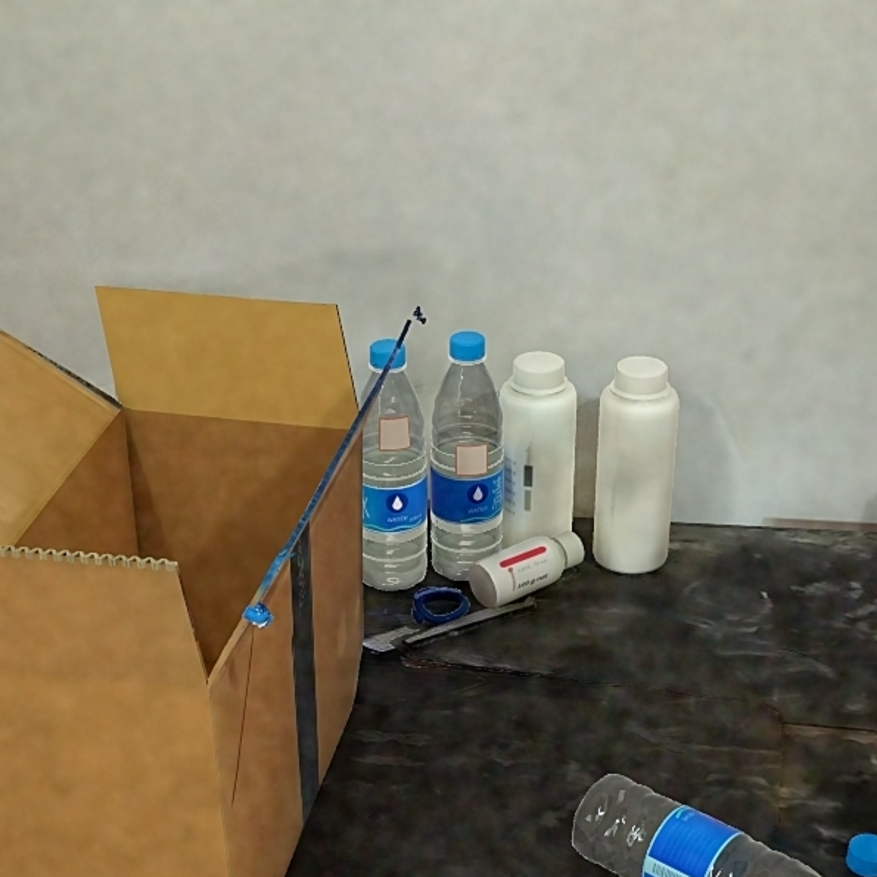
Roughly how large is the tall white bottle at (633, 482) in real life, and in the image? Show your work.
True size ≈ 19.3 cm
Edge pixels: (627, 573), (642, 356)
Apparent size = √((642 - 627)² + (573 - 356)²) = 218 px
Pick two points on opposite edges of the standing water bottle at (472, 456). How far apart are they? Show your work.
True size ≈ 6.3 cm
Edge pixels: (430, 456), (503, 456)
Apparent size = 503 - 430 = 73 px
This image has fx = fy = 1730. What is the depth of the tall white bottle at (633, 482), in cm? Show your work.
Distance = focal length · true size / apparent size = 1730 · 19.3 / 218 = 153.2 cm
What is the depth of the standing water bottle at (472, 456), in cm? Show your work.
Distance = focal length · true size / apparent size = 1730 · 6.3 / 73 = 149.3 cm
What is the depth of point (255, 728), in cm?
110.1
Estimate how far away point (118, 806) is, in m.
1.06
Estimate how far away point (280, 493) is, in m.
1.33
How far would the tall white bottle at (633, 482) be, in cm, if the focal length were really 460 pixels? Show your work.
Distance = focal length · true size / apparent size = 460 · 19.3 / 218 = 40.7 cm
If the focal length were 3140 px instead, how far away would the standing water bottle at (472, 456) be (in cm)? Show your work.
Distance = focal length · true size / apparent size = 3140 · 6.3 / 73 = 271.0 cm
